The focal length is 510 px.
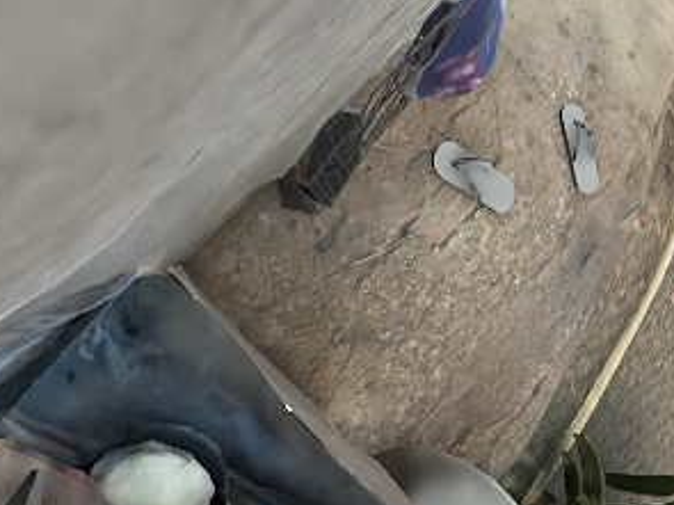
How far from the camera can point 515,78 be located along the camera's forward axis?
1.250 metres

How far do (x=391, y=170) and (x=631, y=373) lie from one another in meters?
1.291

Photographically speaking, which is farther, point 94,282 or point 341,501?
point 341,501

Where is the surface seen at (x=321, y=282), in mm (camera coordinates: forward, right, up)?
(1064, -32, -61)

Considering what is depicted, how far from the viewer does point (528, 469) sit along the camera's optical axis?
4.801ft

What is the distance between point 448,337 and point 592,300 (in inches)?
19.00

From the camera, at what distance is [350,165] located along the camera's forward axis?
37.51 inches

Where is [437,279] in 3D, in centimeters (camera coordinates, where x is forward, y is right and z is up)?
(115.0, 22.9, -6.5)

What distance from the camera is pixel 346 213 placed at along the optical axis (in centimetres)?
108.7

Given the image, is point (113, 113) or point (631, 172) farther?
point (631, 172)

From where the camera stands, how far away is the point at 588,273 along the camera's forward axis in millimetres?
1311

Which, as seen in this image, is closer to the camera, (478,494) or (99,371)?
(99,371)

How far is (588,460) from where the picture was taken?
4.283 ft

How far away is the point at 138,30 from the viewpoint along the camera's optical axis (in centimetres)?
2.3

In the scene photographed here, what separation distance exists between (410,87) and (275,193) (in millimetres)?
390

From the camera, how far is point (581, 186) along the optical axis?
4.197ft

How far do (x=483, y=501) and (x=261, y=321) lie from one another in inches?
23.00
